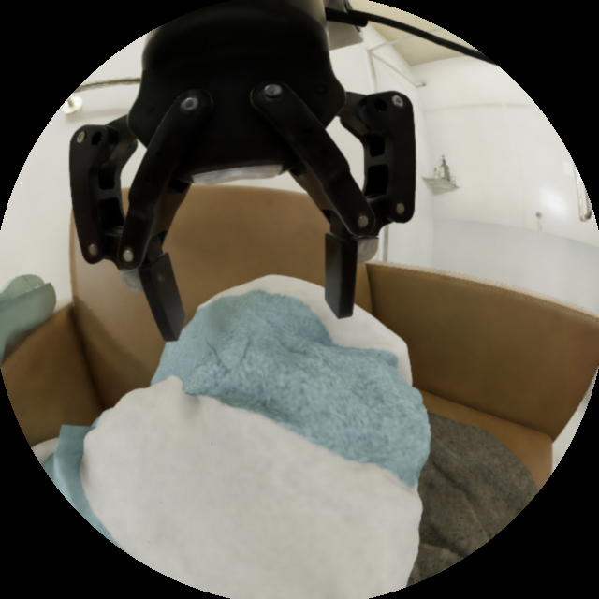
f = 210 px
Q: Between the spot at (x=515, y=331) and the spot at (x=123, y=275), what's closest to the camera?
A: The spot at (x=123, y=275).
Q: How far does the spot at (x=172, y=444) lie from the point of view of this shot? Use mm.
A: Around 60 mm.
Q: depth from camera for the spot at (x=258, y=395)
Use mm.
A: Around 72 mm.
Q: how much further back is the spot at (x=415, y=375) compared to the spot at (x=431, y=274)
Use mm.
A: Around 56 mm.
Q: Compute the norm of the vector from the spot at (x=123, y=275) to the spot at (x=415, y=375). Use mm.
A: Around 515 mm.
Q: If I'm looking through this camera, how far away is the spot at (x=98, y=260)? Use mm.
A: Around 57 mm.
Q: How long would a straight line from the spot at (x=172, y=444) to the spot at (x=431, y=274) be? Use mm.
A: Around 439 mm.
